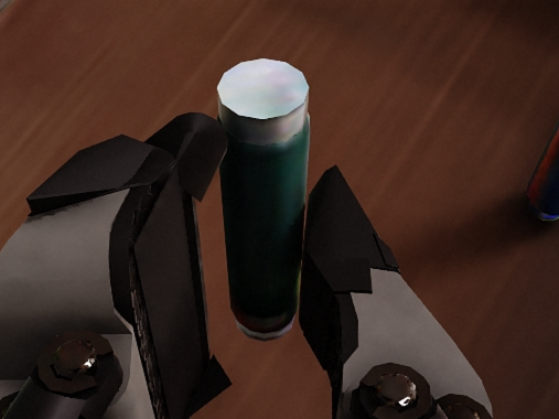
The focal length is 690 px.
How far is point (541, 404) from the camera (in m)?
0.19
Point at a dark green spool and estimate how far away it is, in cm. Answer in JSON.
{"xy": [247, 183], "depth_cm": 11.4}
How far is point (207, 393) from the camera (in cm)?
12.9
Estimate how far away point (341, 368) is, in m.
0.10
